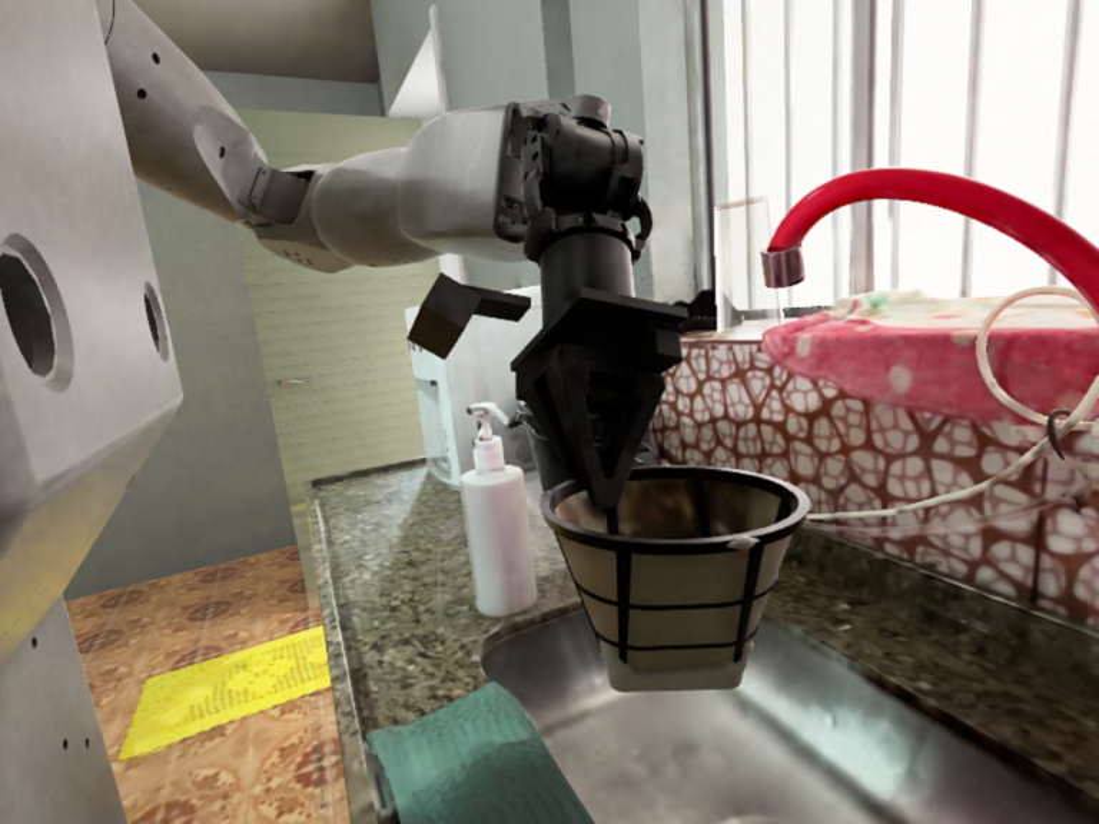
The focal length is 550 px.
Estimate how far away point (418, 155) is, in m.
0.421
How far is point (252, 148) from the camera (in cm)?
56.4
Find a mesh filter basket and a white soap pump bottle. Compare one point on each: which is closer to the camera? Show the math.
Mesh filter basket: pixel (646, 575), depth ≈ 21.5 cm
White soap pump bottle: pixel (490, 540), depth ≈ 61.0 cm
Comparison: 21.5 < 61.0
Answer: mesh filter basket
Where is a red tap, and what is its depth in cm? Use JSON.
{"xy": [1085, 279], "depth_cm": 29.5}
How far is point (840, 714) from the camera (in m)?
0.531
